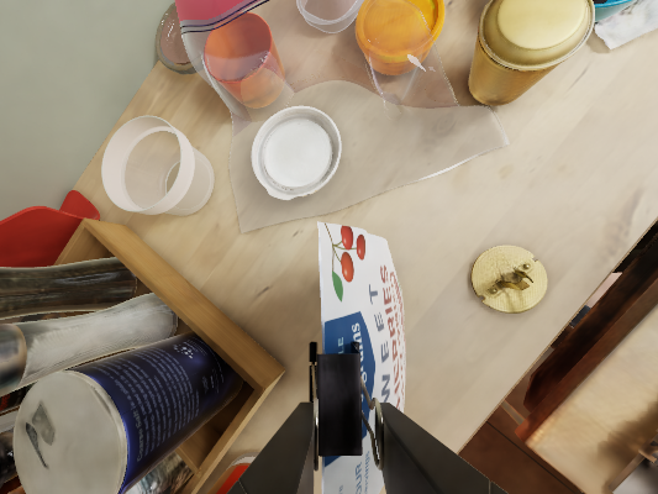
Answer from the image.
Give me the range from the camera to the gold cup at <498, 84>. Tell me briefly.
It's 9.3 inches away.
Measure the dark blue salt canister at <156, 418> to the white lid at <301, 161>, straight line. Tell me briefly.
Estimated: 9.5 inches.
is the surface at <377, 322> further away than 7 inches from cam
no
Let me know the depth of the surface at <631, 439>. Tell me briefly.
Maybe 10.8 inches.
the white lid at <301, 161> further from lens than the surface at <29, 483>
yes
